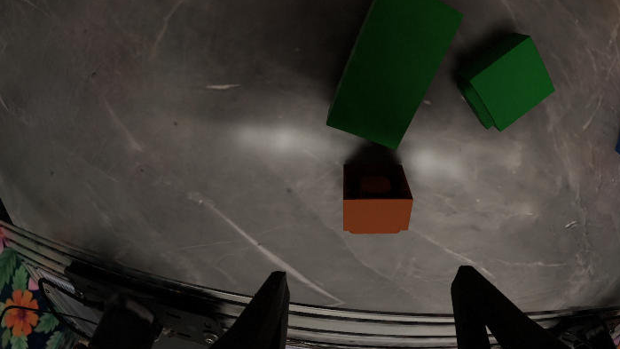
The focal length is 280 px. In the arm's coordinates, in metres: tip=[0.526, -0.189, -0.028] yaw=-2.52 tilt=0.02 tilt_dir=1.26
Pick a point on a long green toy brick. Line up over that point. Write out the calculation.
Long green toy brick: at (406, 25)
Going straight down, the gripper lands at: (368, 215)
Error right in the image ≈ 0.010 m
Error up in the image ≈ 0.083 m
Image right, in the arm's axes = (cos(yaw), sin(yaw)) = (cos(-2.52), sin(-2.52)) = (-0.813, -0.582)
Image up, in the arm's axes = (-sin(yaw), cos(yaw)) = (0.582, -0.813)
Move = error right · image right + error up · image up = 0.010 · (-0.813, -0.582) + 0.083 · (0.582, -0.813) = (0.040, -0.073) m
Target = tip + move = (0.526, -0.189) + (0.040, -0.073) = (0.566, -0.262) m
Length of the move = √(0.040² + (-0.073)²) = 0.083 m
Already lined up (within 0.02 m)? 0.083 ≥ 0.02, so no
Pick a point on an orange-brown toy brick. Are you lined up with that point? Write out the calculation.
Orange-brown toy brick: at (384, 194)
Going straight down, the gripper lands at: (368, 215)
Error right in the image ≈ 0.008 m
Error up in the image ≈ 0.006 m
Image right, in the arm's axes = (cos(yaw), sin(yaw)) = (cos(-2.52), sin(-2.52)) = (-0.813, -0.582)
Image up, in the arm's axes = (-sin(yaw), cos(yaw)) = (0.582, -0.813)
Move = error right · image right + error up · image up = 0.008 · (-0.813, -0.582) + 0.006 · (0.582, -0.813) = (-0.003, -0.010) m
Target = tip + move = (0.526, -0.189) + (-0.003, -0.010) = (0.523, -0.199) m
Length of the move = √((-0.003)² + (-0.010)²) = 0.010 m
Lined up (within 0.02 m)? 0.010 < 0.02, so yes
